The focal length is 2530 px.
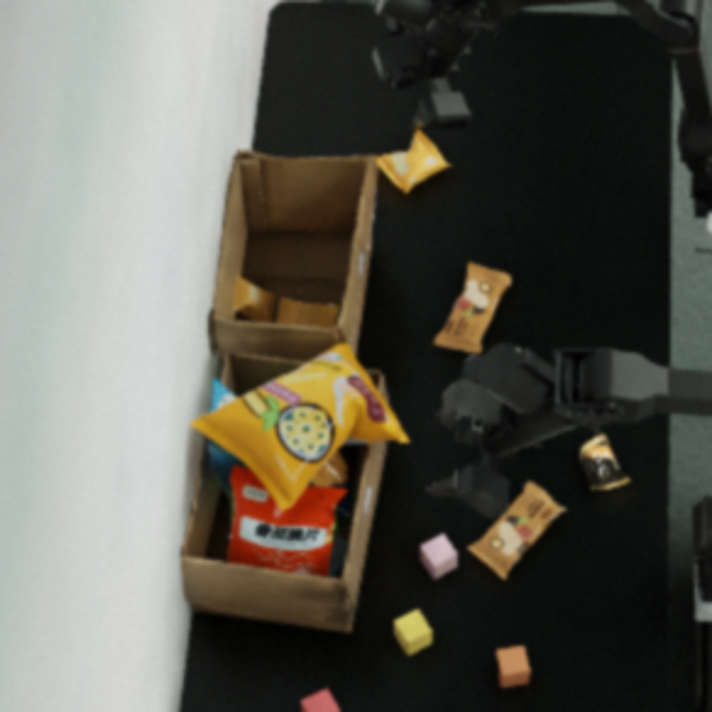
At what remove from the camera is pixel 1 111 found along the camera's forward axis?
6.340ft

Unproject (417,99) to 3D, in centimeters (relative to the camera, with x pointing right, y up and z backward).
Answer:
(8.8, 37.0, -364.1)

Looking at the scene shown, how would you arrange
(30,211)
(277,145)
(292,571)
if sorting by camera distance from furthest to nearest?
(277,145) > (292,571) > (30,211)

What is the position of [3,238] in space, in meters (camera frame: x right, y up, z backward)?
(-0.274, 0.091, -1.967)

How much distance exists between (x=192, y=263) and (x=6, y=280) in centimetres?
109.8

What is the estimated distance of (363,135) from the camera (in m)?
3.606

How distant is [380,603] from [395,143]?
73.5cm

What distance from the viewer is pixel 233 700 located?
312.4 centimetres

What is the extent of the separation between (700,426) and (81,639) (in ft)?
6.215

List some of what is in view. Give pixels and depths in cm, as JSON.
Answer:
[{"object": "brown cardboard box", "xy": [307, 201], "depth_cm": 343.8}, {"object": "large chips bag", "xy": [307, 424], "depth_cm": 307.3}]

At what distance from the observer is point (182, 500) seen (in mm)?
3104

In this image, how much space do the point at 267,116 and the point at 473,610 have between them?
0.845m

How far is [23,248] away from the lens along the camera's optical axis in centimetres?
204.6

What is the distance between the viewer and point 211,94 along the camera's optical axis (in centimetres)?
318.0

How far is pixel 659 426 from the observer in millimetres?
3324

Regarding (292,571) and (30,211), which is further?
(292,571)

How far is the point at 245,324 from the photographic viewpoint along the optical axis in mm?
3219
